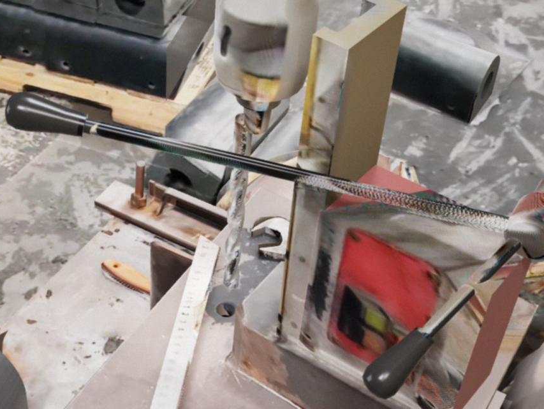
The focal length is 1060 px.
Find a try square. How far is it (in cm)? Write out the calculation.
Position in the image: (198, 303)
Edges: (175, 321), (199, 328)
Span in the image = √((199 - 175)² + (328 - 321)²) = 25 px
True span ≈ 2.5 cm
Depth = focal length · true span / span in the image = 1060 · 2.5 / 25 = 106.0 cm
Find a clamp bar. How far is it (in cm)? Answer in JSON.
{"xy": [190, 226], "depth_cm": 139.2}
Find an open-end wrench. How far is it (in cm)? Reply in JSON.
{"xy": [280, 222], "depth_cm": 115.9}
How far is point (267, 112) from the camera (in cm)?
89.3
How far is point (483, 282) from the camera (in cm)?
79.1
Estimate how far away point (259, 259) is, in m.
1.13
